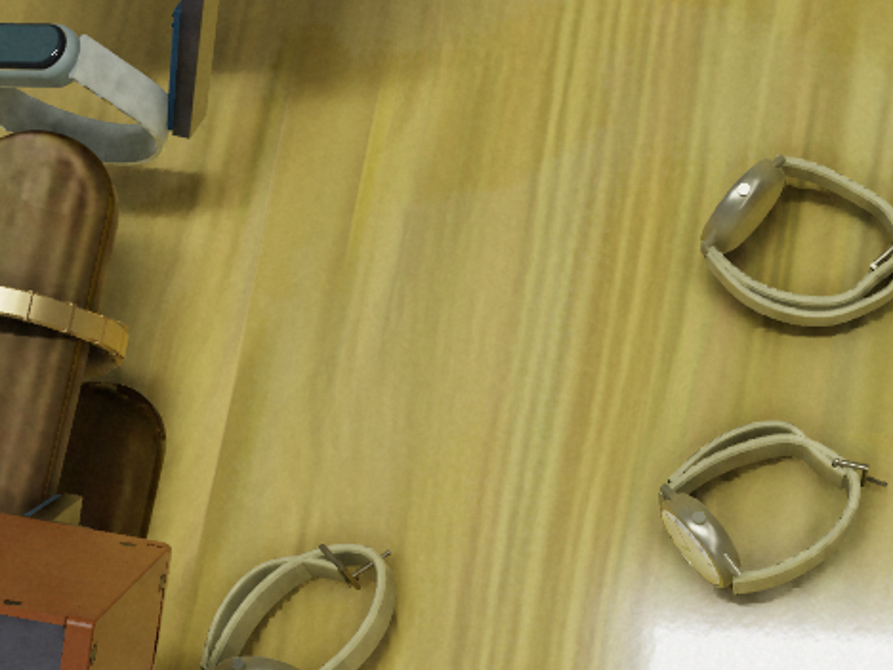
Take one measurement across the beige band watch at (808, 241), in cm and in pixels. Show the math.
Actual span ≈ 4.9 cm
Edges: (771, 318), (842, 175)
Span in pixels = √((842 − 771)² + (318 − 175)²) = 160 px
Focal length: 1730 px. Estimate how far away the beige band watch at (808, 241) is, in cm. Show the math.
Distance from the camera = focal length × actual span / span in pixels = 1730 × 4.9 / 160 = 53.0 cm
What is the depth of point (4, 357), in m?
0.544
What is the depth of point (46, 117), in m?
0.595
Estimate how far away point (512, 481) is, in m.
0.562
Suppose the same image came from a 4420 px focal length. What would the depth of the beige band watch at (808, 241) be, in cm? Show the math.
Distance from the camera = focal length × actual span / span in pixels = 4420 × 4.9 / 160 = 135.4 cm
